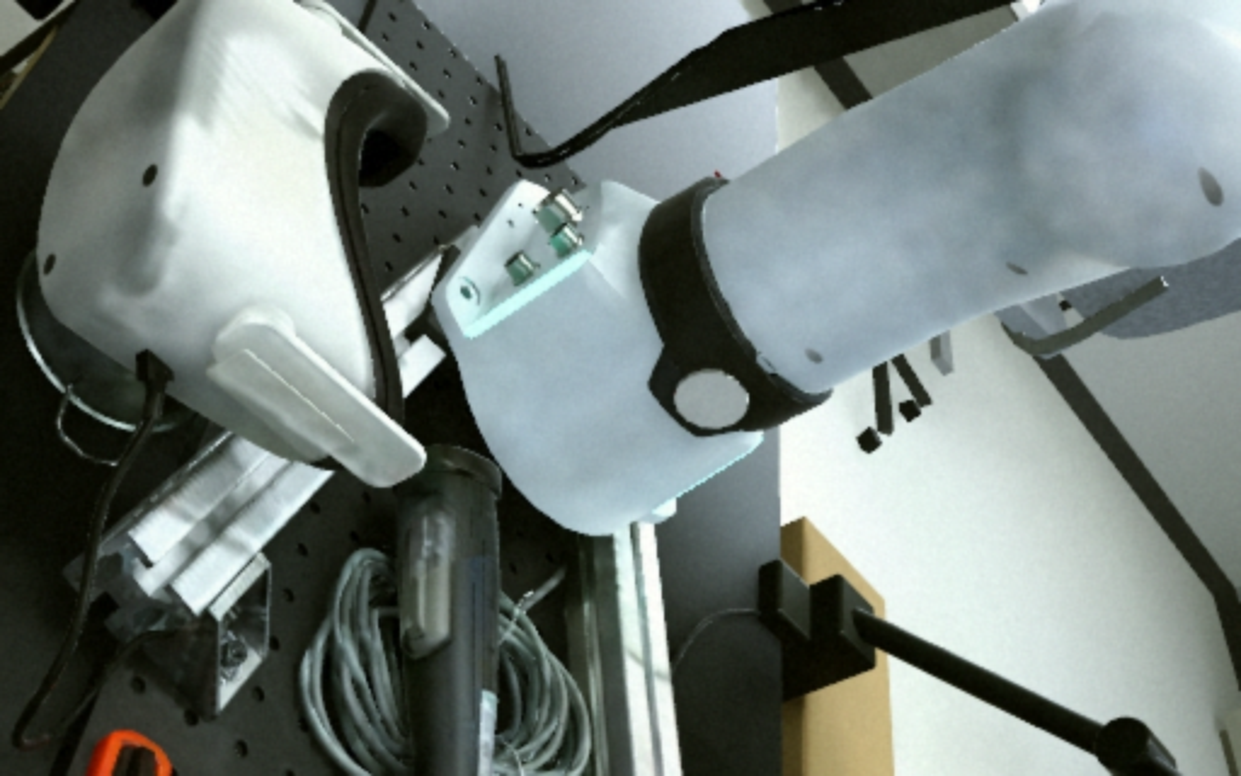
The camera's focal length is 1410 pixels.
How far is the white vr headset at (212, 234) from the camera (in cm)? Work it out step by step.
Real size ≈ 11.6 cm
Edge pixels: (39, 223), (368, 245)
Apparent size = √((368 - 39)² + (245 - 223)²) = 330 px
Distance from the camera = focal length × real size / apparent size = 1410 × 11.6 / 330 = 49.6 cm
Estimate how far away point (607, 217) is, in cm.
71.3
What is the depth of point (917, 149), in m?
0.569
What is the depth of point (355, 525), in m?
0.653
